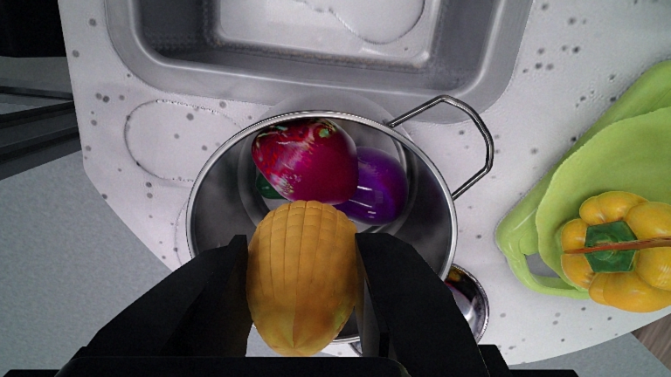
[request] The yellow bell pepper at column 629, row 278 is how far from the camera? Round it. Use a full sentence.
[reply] The photo places the yellow bell pepper at column 629, row 278 at a depth of 5in.
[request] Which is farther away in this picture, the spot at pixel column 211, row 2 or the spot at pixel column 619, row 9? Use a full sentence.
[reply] Of the pair the spot at pixel column 211, row 2 and the spot at pixel column 619, row 9, the one farther out is the spot at pixel column 211, row 2.
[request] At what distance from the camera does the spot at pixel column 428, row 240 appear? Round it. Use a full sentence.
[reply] From the viewpoint of this photo, the spot at pixel column 428, row 240 is 6in away.
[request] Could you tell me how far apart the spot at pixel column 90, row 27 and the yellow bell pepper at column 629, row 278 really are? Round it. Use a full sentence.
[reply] A straight line from the spot at pixel column 90, row 27 to the yellow bell pepper at column 629, row 278 would be 10in long.
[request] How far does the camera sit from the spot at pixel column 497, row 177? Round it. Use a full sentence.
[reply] The spot at pixel column 497, row 177 is at a depth of 7in.
